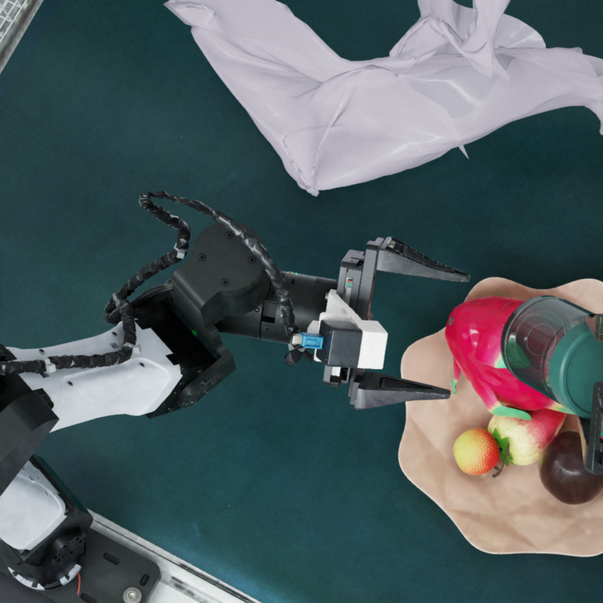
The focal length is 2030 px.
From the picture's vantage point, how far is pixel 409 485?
5.875 ft

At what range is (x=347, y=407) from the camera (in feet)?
5.96

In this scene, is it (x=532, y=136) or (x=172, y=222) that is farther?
(x=532, y=136)

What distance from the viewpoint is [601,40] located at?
189.9 cm

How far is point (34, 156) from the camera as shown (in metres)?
1.92

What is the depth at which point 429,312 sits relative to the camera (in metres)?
1.84

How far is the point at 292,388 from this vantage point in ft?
5.99

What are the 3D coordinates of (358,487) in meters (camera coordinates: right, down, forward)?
(0.051, 0.165, 1.794)

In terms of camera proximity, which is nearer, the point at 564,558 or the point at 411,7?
the point at 564,558

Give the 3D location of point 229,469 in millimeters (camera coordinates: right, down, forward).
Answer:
(-64, 150, 1810)

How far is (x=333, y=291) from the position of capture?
1588 mm

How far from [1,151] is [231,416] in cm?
34.4

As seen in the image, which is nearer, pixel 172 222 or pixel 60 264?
pixel 172 222

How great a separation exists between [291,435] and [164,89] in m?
0.36

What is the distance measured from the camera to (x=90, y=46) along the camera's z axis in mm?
1945

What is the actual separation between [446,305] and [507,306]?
124 mm

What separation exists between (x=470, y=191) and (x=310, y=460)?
0.954 feet
